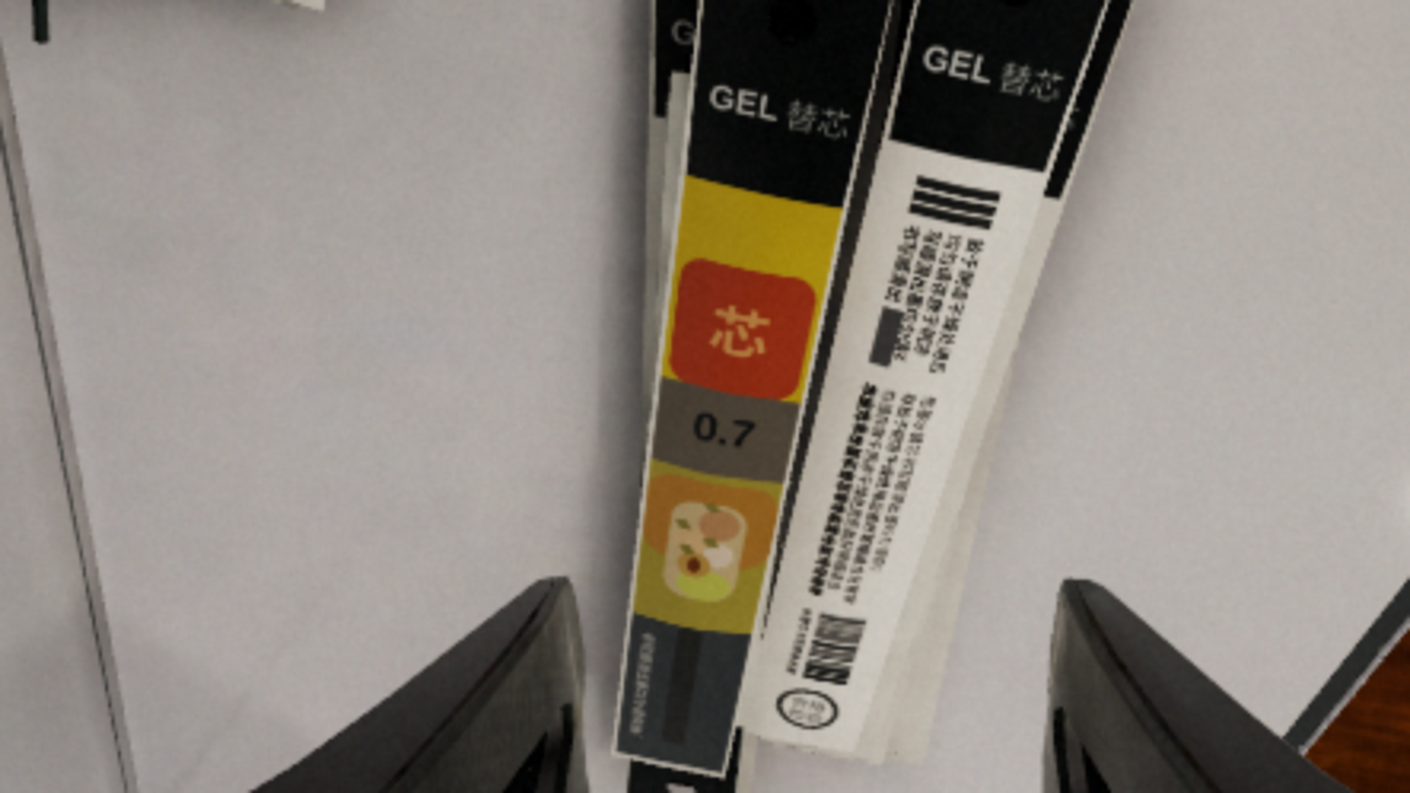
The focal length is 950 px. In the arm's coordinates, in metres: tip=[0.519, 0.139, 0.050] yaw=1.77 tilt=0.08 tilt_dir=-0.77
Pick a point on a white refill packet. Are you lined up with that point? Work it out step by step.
White refill packet: at (918, 374)
Spot straight below the gripper: (845, 304)
Error right in the image ≈ 0.013 m
Error up in the image ≈ -0.012 m
Image right, in the arm's axes = (cos(yaw), sin(yaw)) = (cos(1.77), sin(1.77)) = (-0.198, 0.980)
Image up, in the arm's axes = (-sin(yaw), cos(yaw)) = (-0.980, -0.198)
Move = error right · image right + error up · image up = 0.013 · (-0.198, 0.980) + (-0.012) · (-0.980, -0.198) = (0.009, 0.015) m
Goal = tip + move = (0.519, 0.139) + (0.009, 0.015) = (0.528, 0.154) m
Length of the move = √(0.009² + 0.015²) = 0.017 m
Lined up (within 0.02 m)? 0.017 < 0.02, so yes
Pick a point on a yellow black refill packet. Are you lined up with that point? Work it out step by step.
Yellow black refill packet: at (762, 237)
Spot straight below the gripper: (845, 304)
Error right in the image ≈ -0.013 m
Error up in the image ≈ 0.015 m
Image right, in the arm's axes = (cos(yaw), sin(yaw)) = (cos(1.77), sin(1.77)) = (-0.198, 0.980)
Image up, in the arm's axes = (-sin(yaw), cos(yaw)) = (-0.980, -0.198)
Move = error right · image right + error up · image up = -0.013 · (-0.198, 0.980) + 0.015 · (-0.980, -0.198) = (-0.012, -0.016) m
Goal = tip + move = (0.519, 0.139) + (-0.012, -0.016) = (0.507, 0.123) m
Length of the move = √((-0.012)² + (-0.016)²) = 0.02000 m
Lined up (within 0.02 m)? 0.02000 ≥ 0.02, so no
